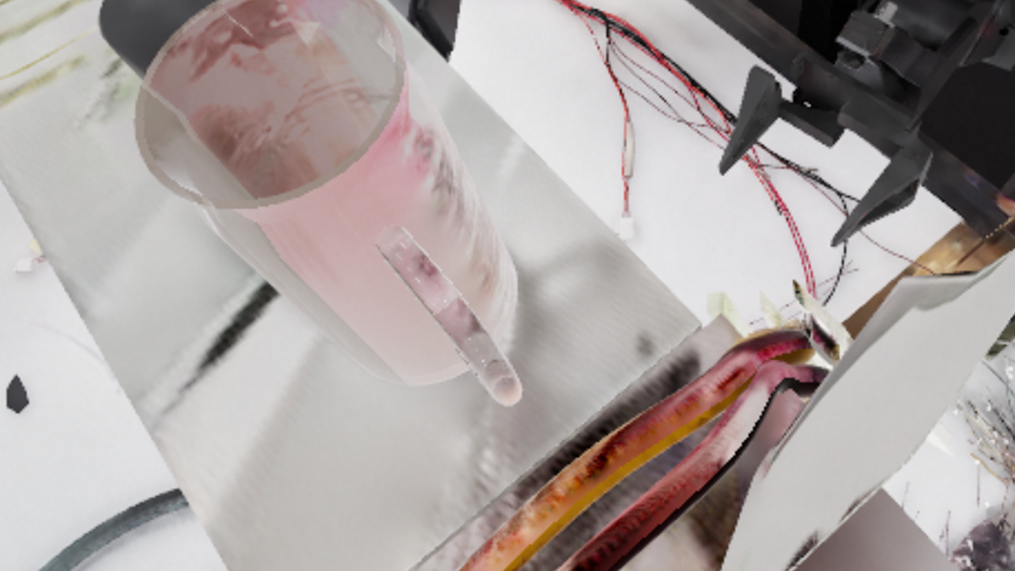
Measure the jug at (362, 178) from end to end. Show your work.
Actual size ≈ 17.4 cm
Opposite edges: (189, 18), (512, 317)
Size in the image = √((512 - 189)² + (317 - 18)²) = 440 px
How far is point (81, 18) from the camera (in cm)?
53.1
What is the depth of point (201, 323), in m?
0.434
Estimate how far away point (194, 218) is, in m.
0.460
